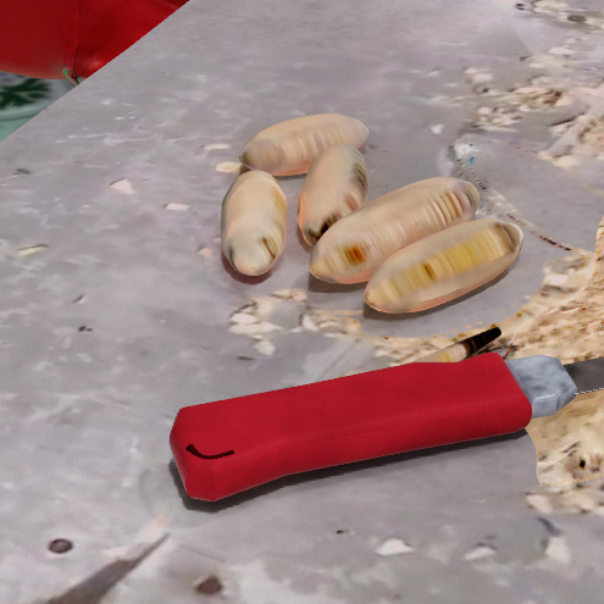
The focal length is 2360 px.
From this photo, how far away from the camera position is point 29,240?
1.045 m

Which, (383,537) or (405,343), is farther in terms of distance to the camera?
(405,343)

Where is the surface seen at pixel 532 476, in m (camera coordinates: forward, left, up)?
(0.864, -0.084, -0.064)

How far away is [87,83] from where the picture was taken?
118.6cm

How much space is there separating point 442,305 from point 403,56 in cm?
25.0

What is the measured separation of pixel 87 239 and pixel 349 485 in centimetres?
23.0

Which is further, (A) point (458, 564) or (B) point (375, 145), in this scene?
(B) point (375, 145)

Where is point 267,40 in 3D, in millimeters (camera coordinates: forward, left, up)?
(1218, 18, 134)

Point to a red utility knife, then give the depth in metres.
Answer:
[308, 414], 0.863 metres

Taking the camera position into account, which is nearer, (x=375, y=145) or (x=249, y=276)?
(x=249, y=276)

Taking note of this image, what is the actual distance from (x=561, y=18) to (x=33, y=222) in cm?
31.9

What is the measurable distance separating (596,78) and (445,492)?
0.357m

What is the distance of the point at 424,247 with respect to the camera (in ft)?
3.167

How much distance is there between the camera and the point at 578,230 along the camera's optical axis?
3.357ft

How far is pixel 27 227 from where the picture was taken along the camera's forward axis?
1056 mm

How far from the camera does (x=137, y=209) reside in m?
1.065

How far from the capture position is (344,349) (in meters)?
0.949

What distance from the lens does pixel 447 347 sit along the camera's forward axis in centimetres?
92.9
